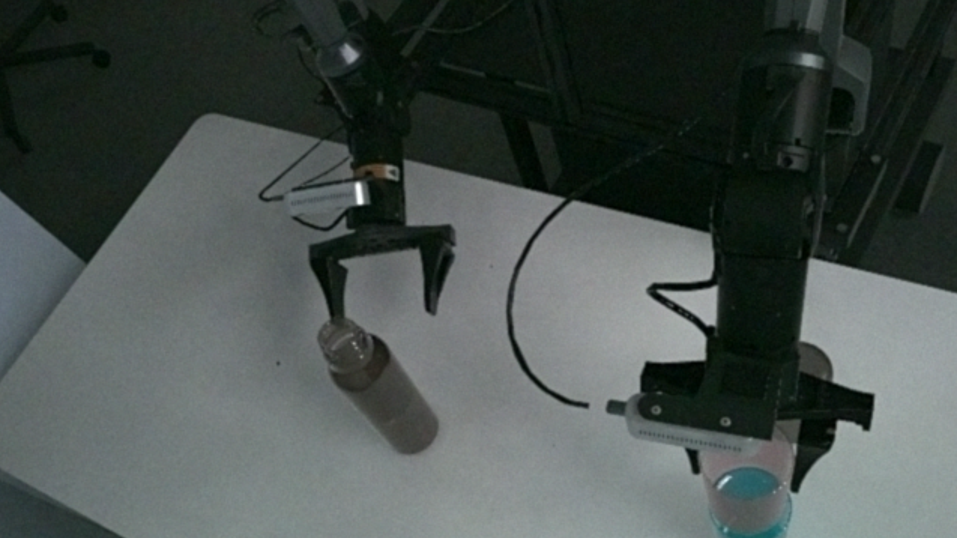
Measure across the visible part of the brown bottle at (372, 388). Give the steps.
True size ~ 6.4 cm
Opposite edges: (353, 406), (401, 363)
Apparent size = sqrt((401 - 353)**2 + (406 - 363)**2) = 64 px
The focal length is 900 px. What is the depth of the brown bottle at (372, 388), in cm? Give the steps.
Depth = focal length * true size / apparent size = 900 * 6.4 / 64 = 90.0 cm
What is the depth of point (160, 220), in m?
1.31
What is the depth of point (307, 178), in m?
1.27
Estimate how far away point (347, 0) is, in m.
1.09
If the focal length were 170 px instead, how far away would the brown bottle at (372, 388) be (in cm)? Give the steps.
Depth = focal length * true size / apparent size = 170 * 6.4 / 64 = 17.0 cm
